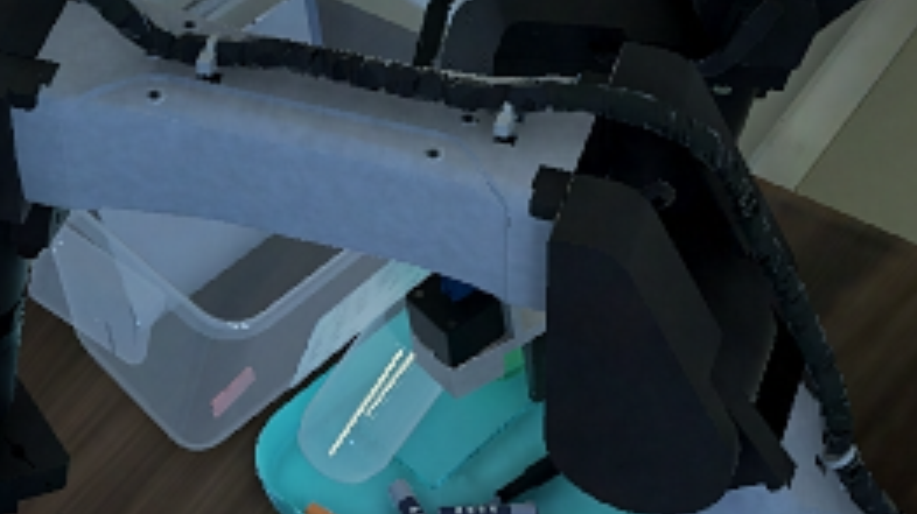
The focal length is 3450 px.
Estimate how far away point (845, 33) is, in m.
2.698
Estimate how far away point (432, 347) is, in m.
1.419
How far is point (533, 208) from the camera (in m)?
1.055
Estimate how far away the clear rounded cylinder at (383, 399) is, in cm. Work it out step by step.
Real span ≈ 4.4 cm
Endpoints: (336, 363), (415, 423)
Span in pixels = √((415 - 336)² + (423 - 363)²) = 99 px
Distance = focal length · real span / span in pixels = 3450 · 4.4 / 99 = 153.3 cm
